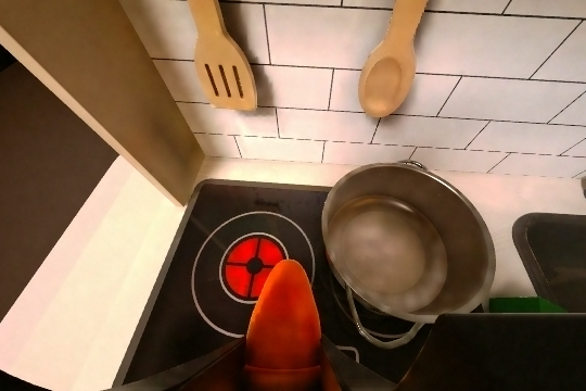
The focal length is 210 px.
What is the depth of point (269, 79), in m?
0.175
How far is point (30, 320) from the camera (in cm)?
16.9
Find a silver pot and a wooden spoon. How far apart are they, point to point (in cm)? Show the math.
Silver pot: at (412, 247), depth ~ 19.9 cm
Wooden spoon: at (397, 73), depth ~ 14.0 cm
Gap across the image ~ 13.5 cm
Depth gap = 19.9 - 14.0 = 5.9 cm
Straight-line distance = sqrt(gap across the image**2 + depth gap**2) = sqrt(13.5**2 + 5.9**2) = 14.7 cm
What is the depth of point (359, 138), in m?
0.220
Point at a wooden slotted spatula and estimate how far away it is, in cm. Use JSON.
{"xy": [218, 74], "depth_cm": 15.1}
